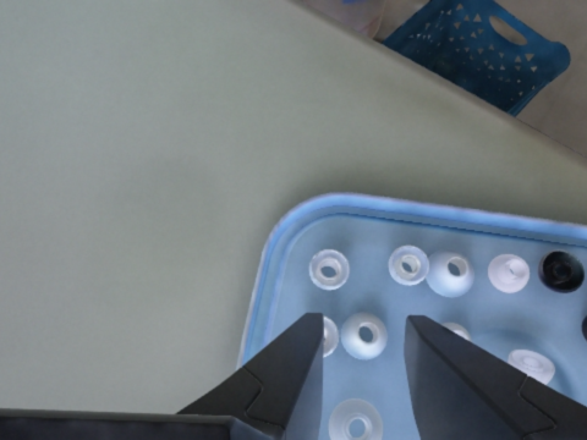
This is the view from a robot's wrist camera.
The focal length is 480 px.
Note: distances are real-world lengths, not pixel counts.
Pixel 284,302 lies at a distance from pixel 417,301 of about 4.3 cm.
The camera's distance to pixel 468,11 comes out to 93.8 cm.
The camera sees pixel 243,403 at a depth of 6.3 cm.
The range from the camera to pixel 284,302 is 15.4 cm.
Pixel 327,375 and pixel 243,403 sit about 8.8 cm from each other.
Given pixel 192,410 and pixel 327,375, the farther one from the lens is pixel 327,375.
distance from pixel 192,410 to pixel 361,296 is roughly 10.0 cm
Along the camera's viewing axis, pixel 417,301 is 15.4 cm out.
